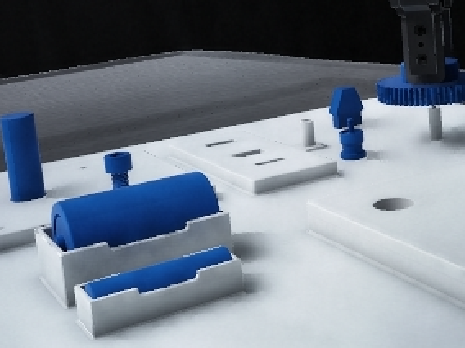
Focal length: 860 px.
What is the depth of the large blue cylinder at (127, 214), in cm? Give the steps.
Actual span ≈ 6.3 cm
Edges: (52, 231), (215, 195)
Span in pixels = √((215 − 52)² + (231 − 195)²) = 167 px
Distance = focal length × actual span / span in pixels = 860 × 6.3 / 167 = 32.4 cm
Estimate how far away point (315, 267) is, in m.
0.324
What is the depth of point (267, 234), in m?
0.366
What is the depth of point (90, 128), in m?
0.668
